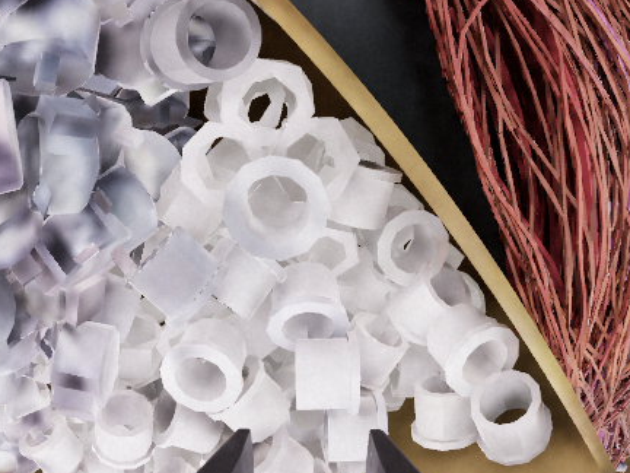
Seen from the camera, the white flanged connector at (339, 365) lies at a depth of 12.6 centimetres.
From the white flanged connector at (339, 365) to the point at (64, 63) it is 10.0 centimetres.
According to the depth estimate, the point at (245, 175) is 10.5 centimetres from the camera.
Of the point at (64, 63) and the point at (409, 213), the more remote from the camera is the point at (409, 213).
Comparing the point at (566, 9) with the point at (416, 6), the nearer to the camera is the point at (566, 9).
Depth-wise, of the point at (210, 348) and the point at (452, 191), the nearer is the point at (210, 348).
